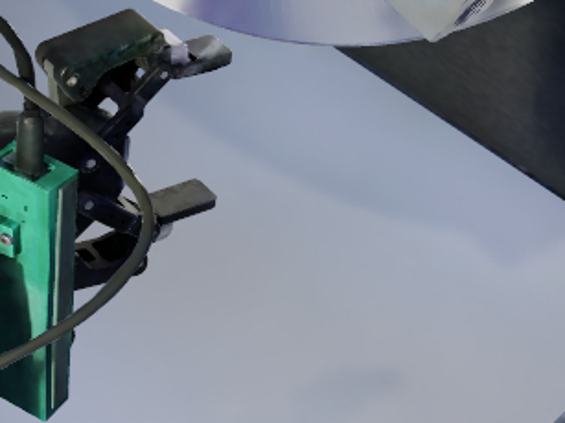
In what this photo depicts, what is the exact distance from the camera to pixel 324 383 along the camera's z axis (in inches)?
72.54

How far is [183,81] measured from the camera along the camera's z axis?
219.0cm

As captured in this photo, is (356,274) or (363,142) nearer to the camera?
(356,274)

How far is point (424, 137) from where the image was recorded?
222.0 centimetres

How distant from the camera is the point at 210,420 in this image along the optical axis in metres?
1.764

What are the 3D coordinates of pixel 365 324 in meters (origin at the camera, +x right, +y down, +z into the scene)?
(0.096, 0.132, 1.927)

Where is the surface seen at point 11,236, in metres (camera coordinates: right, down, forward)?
(-0.116, 0.011, 0.703)

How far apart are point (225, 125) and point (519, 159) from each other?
401 mm

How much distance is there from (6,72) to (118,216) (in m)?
0.187

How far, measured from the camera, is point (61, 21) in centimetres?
222.9

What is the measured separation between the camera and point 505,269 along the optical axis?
205.6 cm

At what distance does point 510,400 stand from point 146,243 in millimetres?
1332

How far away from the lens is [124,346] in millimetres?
1815

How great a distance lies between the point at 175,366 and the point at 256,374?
91 millimetres

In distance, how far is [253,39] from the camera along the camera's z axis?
2.297 m

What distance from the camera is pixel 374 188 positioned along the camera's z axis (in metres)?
2.116

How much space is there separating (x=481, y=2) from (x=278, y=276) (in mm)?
824

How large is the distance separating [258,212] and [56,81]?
125.0 cm

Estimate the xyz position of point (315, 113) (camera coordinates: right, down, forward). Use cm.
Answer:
(4.4, -13.1, 220.5)
